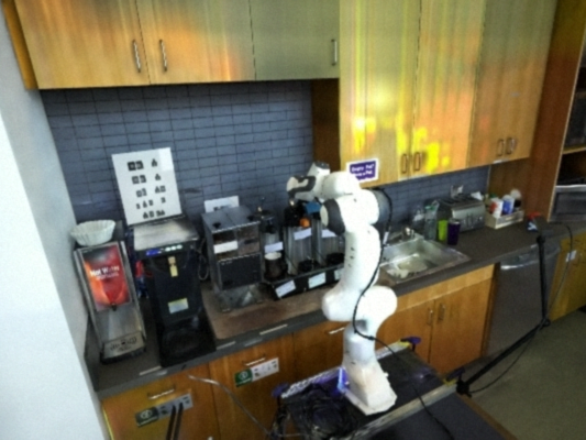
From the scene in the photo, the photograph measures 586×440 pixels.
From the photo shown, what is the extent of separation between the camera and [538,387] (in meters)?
2.227

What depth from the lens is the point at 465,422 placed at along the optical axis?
1.167 meters

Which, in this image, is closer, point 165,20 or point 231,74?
point 165,20

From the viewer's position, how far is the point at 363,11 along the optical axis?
5.320ft

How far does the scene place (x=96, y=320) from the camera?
4.839ft

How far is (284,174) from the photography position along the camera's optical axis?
2029mm

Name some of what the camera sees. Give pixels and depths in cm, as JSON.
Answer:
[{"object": "white rectangular sheet", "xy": [136, 187], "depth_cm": 147.0}]

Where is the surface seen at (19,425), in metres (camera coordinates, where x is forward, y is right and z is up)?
(1.166, -0.859, -0.645)

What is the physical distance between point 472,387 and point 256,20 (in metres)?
2.402

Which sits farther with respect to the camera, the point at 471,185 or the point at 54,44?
the point at 471,185

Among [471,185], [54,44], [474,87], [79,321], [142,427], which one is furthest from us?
[471,185]

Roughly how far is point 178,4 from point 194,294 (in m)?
1.137

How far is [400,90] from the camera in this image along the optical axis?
1827 mm

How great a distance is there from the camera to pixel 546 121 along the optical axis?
2.291 meters

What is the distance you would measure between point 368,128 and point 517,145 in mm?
1210

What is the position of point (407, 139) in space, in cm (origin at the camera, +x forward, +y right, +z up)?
(193.5, 61.8, 43.6)

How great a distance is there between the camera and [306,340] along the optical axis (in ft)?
5.516

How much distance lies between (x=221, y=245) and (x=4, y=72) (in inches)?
35.66
